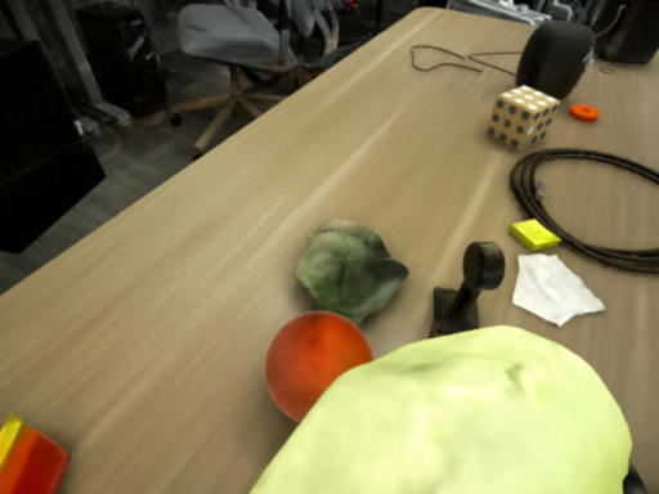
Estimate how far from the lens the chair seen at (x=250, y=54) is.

Approx. 138.7 cm

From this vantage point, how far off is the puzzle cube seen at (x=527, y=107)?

Approx. 48.8 cm

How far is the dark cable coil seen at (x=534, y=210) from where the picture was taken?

Approx. 43.0 cm

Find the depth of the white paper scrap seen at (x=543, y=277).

Approx. 37.0 cm

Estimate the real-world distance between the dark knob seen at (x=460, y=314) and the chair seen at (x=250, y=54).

Approx. 135.6 cm

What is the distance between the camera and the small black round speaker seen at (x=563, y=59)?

Approx. 55.6 cm

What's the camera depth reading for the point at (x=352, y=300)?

Approx. 31.4 cm

